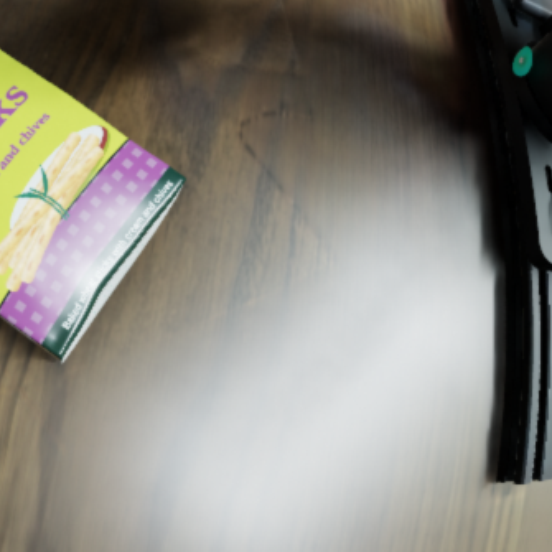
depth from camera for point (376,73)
~24.8 centimetres.
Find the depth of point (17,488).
~15.4 centimetres.
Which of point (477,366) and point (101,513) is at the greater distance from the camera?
Point (477,366).
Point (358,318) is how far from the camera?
~21.3 centimetres.
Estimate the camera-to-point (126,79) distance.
~19.8 centimetres.
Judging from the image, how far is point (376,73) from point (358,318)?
~12.9 centimetres.
